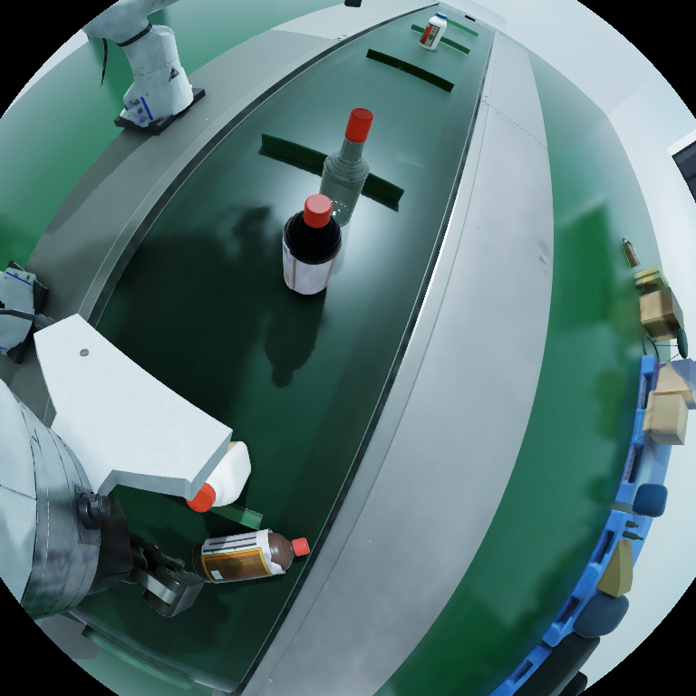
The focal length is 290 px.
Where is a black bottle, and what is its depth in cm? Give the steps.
Pixel: (315, 268)
Endpoints: (282, 253), (338, 253)
Apparent span = 338 - 282 = 56 px
Physical span ≈ 7.0 cm
Distance = focal length * physical span / apparent span = 290 * 7.0 / 56 = 36.2 cm
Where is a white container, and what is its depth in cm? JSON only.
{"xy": [430, 38], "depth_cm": 66.3}
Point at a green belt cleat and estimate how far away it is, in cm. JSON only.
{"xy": [247, 516], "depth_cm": 38.0}
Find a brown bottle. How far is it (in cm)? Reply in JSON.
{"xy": [230, 559], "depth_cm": 31.1}
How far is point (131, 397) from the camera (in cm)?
10.7
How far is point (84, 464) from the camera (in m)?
0.077
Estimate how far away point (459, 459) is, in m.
0.458
